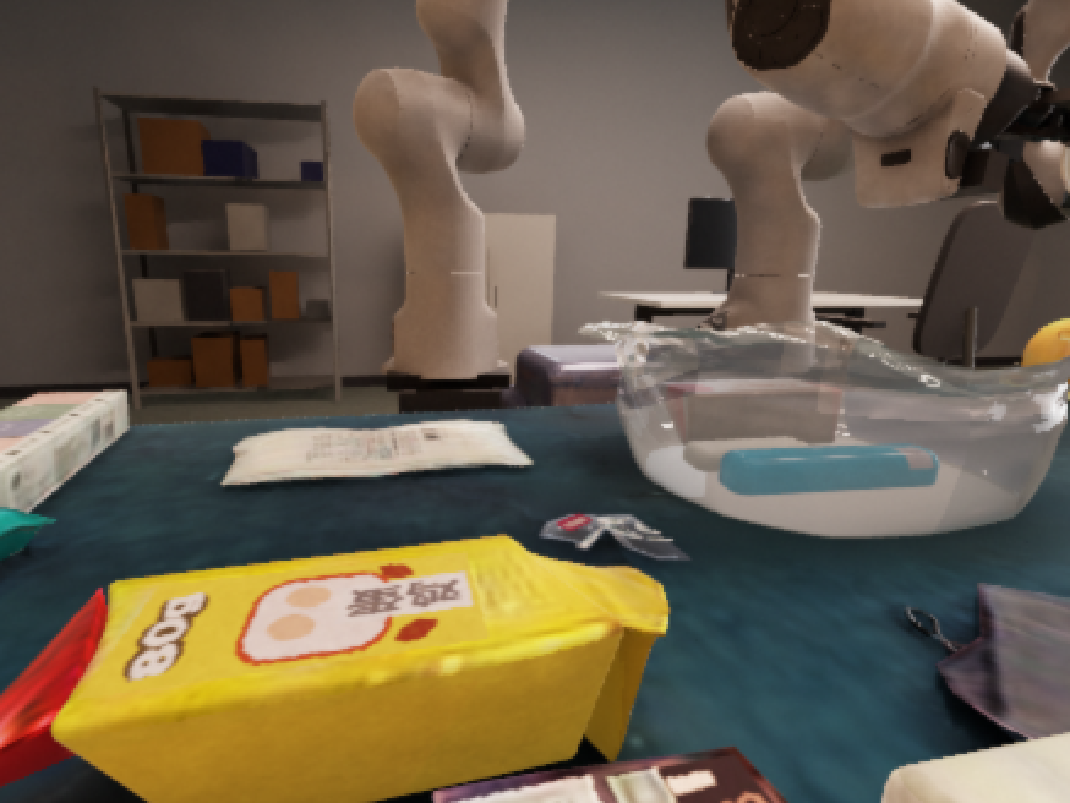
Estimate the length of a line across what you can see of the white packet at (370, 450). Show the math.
Real size ≈ 23.5 cm
Edges: (237, 458), (511, 442)
Apparent size = √((511 - 237)² + (458 - 442)²) = 274 px
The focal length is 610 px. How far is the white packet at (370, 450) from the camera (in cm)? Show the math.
Depth = focal length × real size / apparent size = 610 × 23.5 / 274 = 52.3 cm
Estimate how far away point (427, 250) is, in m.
0.797
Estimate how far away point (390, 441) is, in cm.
52.7
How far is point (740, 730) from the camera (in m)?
0.227
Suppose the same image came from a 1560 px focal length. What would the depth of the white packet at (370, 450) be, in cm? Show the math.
Depth = focal length × real size / apparent size = 1560 × 23.5 / 274 = 133.8 cm
